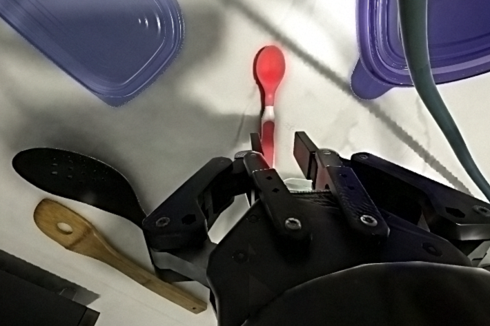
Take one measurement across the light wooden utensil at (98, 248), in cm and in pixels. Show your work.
Actual span ≈ 28.1 cm
Edges: (36, 206), (191, 312)
Span in pixels = √((191 − 36)² + (312 − 206)²) = 188 px
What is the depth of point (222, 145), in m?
0.223
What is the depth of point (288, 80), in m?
0.195
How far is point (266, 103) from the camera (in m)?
0.195
